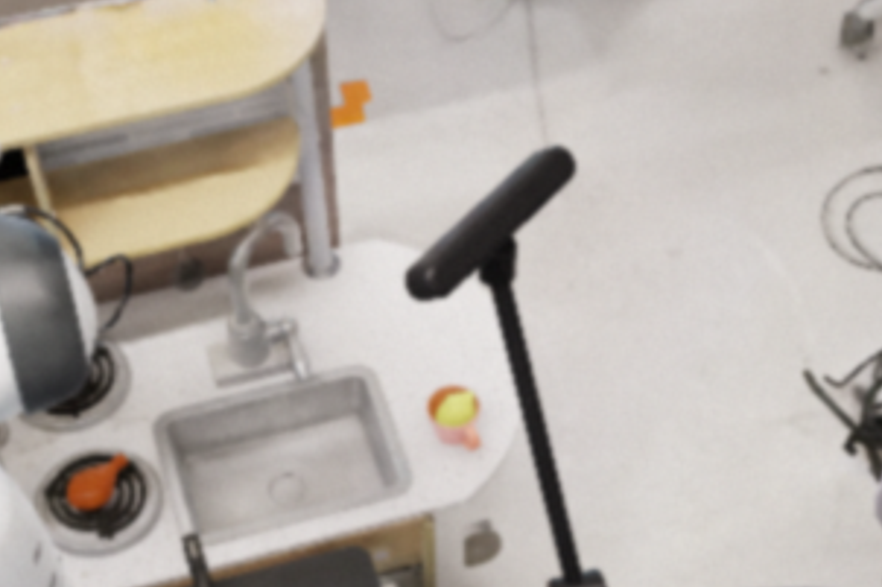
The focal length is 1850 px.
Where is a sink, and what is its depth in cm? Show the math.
Position in the image: (267, 430)
Opposite edges: (166, 484), (393, 424)
Apparent span = sqrt((393 - 166)^2 + (484 - 424)^2) = 235 px
Real span ≈ 25.2 cm
Distance = focal length * real span / apparent span = 1850 * 25.2 / 235 = 198.4 cm
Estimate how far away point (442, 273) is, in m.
1.248
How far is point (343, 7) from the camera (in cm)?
320.6
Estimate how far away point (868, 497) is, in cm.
265.3
